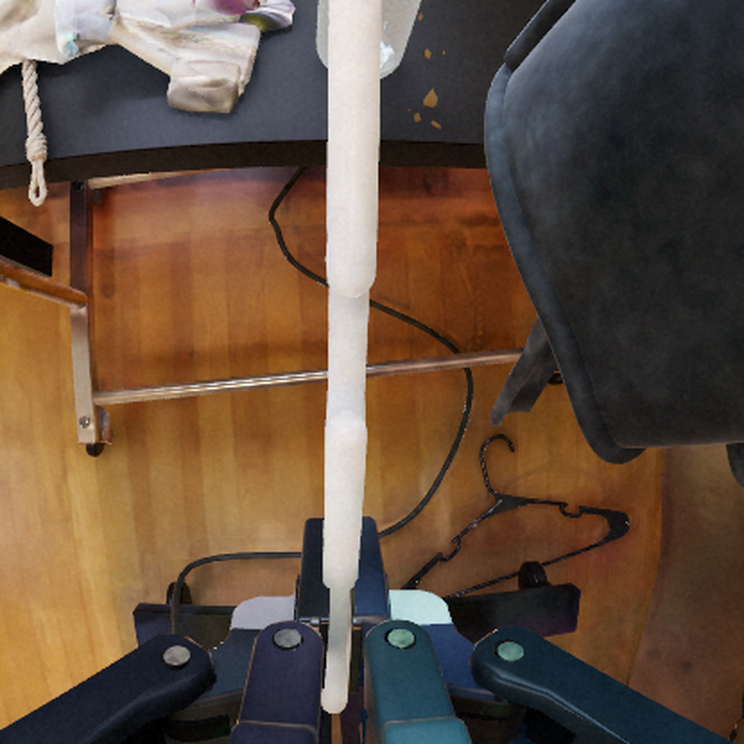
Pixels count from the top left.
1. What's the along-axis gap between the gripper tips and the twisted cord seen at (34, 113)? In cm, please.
Close to 27.2 centimeters.
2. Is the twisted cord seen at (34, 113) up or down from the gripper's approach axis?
Shift up.
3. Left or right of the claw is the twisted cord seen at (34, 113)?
My answer: left.
